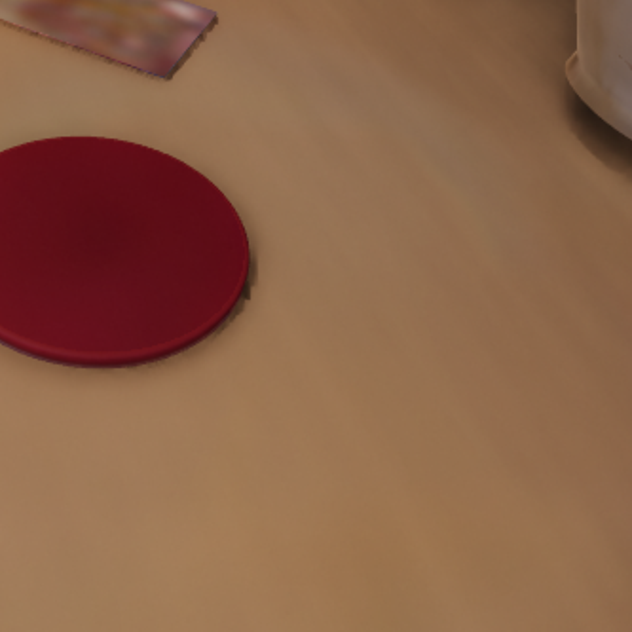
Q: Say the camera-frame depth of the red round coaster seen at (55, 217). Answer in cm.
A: 19 centimetres
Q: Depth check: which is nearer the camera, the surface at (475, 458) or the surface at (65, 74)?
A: The surface at (475, 458)
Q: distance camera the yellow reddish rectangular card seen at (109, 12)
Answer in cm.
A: 27 centimetres
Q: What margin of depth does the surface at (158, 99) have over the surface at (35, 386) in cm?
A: 8 centimetres
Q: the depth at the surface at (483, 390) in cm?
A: 21 centimetres
